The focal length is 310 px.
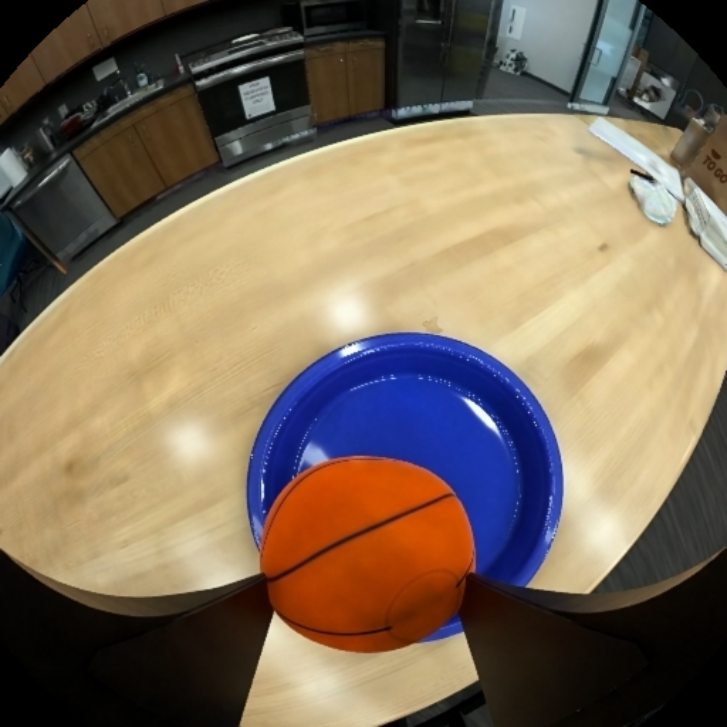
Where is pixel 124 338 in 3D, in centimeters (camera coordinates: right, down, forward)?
(-24.8, -2.6, 25.9)

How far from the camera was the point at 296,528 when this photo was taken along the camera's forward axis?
87 mm

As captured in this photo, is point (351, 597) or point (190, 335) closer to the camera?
point (351, 597)

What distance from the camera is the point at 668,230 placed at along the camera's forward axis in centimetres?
32.6

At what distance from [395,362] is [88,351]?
13.04 inches

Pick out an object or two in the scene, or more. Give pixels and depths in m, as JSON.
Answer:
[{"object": "crumpled napkin", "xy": [649, 195], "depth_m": 0.322}, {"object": "orange ball", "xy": [379, 560], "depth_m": 0.077}]

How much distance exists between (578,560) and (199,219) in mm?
522

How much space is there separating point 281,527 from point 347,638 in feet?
0.141

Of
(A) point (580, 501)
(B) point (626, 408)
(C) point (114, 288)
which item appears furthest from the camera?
(C) point (114, 288)

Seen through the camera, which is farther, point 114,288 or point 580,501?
point 114,288

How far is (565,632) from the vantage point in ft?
0.111

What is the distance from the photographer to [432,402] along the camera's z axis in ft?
0.753

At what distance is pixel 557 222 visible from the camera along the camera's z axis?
0.309 m

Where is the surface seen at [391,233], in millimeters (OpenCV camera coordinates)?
(28, -130, 296)

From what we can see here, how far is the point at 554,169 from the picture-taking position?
358 millimetres

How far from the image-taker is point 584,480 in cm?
20.2

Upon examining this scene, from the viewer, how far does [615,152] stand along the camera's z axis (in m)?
0.419
